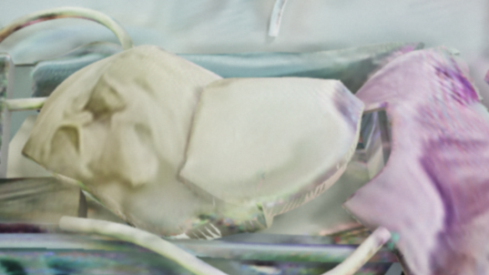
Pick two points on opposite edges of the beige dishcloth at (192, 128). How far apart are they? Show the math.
Actual span ≈ 8.3 cm
Edge pixels: (172, 238), (204, 68)
Apparent span = √((204 − 172)² + (238 − 68)²) = 173 px
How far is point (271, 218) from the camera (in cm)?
25.7
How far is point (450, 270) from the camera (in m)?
0.230
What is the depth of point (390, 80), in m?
0.303
